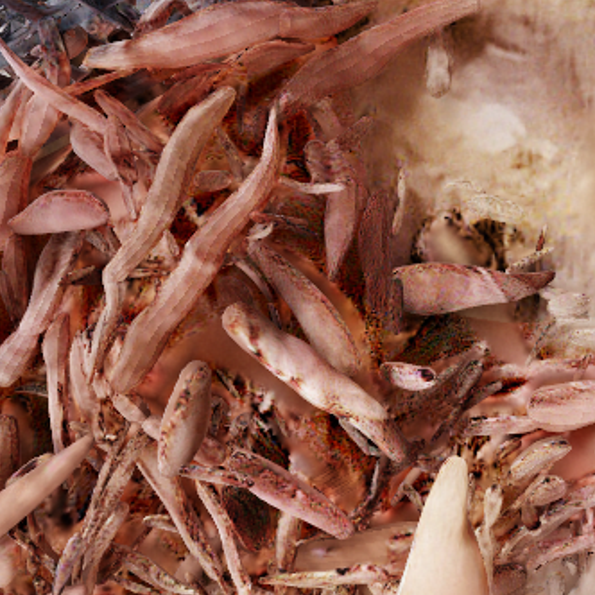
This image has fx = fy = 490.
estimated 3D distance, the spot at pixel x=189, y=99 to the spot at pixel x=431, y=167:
14cm
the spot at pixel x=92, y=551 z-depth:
27cm
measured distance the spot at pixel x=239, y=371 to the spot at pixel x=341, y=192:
11cm
